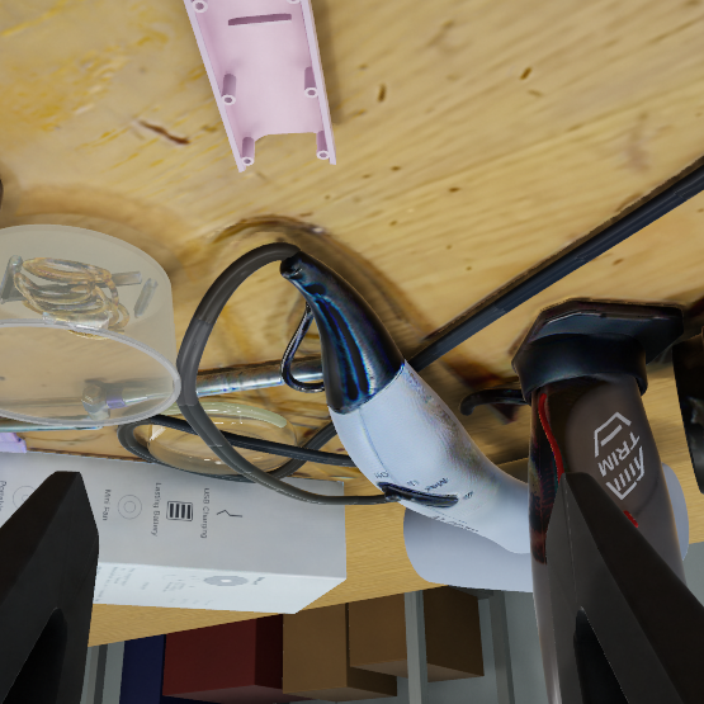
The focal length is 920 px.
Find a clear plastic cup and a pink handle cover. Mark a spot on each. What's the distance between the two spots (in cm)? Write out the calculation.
Clear plastic cup: pixel (5, 310), depth ~ 23.3 cm
Pink handle cover: pixel (270, 27), depth ~ 19.0 cm
Difference across the image ~ 9.1 cm
Depth difference = 23.3 - 19.0 = 4.3 cm
Distance = sqrt(difference across the image**2 + depth difference**2) = sqrt(9.1**2 + 4.3**2) = 10.1 cm
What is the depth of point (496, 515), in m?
0.351
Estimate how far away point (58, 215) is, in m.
0.250
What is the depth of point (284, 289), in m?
0.287
